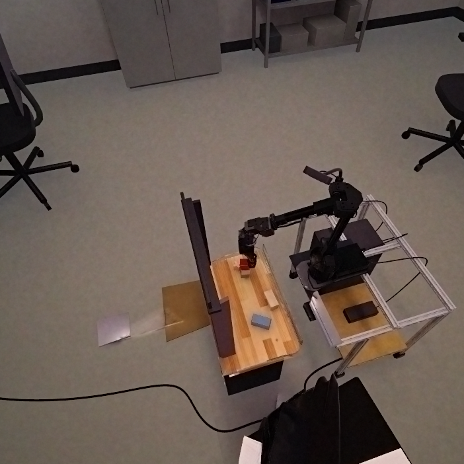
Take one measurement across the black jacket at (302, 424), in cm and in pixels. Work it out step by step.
Actual span ≈ 22.6 cm
Opposite edges: (259, 424), (339, 424)
Span in pixels = 339 - 259 = 80 px
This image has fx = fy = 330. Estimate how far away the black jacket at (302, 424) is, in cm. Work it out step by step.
Distance = focal length × actual span / span in pixels = 330 × 22.6 / 80 = 93.2 cm
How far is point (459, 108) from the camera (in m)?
1.915
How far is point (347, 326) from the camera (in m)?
1.442
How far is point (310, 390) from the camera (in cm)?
98.2
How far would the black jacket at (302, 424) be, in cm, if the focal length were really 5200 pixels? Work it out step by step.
Distance = focal length × actual span / span in pixels = 5200 × 22.6 / 80 = 1469.0 cm
